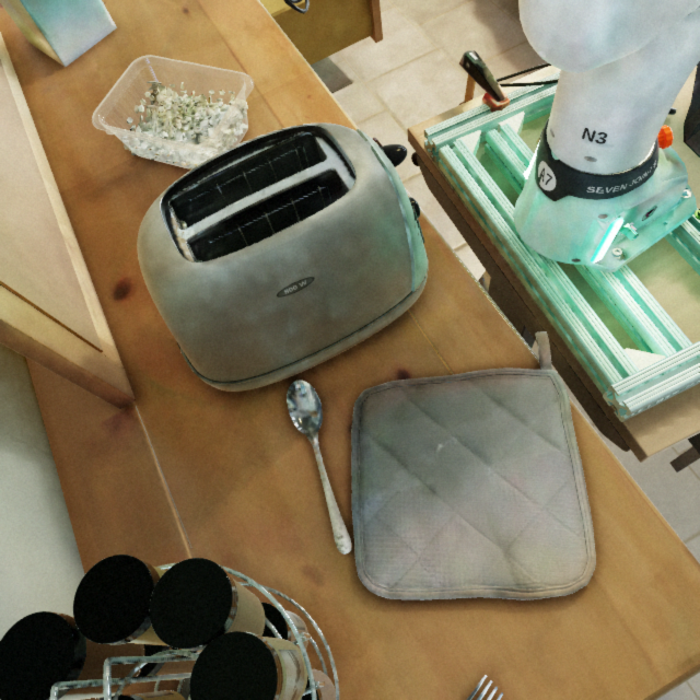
Question: So is the toaster at (282,267) further from the camera than 21 centimeters, would you say? Write 1 for yes and 0 for no.
Answer: 1

Question: please estimate depth for the spice rack at (173,653)
(Unit: centimetres) Reply in plain English.
Answer: It's roughly 35.1 centimeters from the lens.

Question: which of the silver spoon at (305,413) and point (139,243) does the camera see from farther away
Reply in plain English.
Answer: The silver spoon at (305,413) is more distant.

Question: please estimate depth for the grey pot holder at (483,474)
(Unit: centimetres) Reply in plain English.
Answer: 53.4 centimeters, roughly.

Question: Please estimate how far the toaster at (282,267) lies from the spice rack at (173,653). (Unit: centimetres) Reply in plain English.
Answer: Roughly 28.7 centimeters in a straight line.

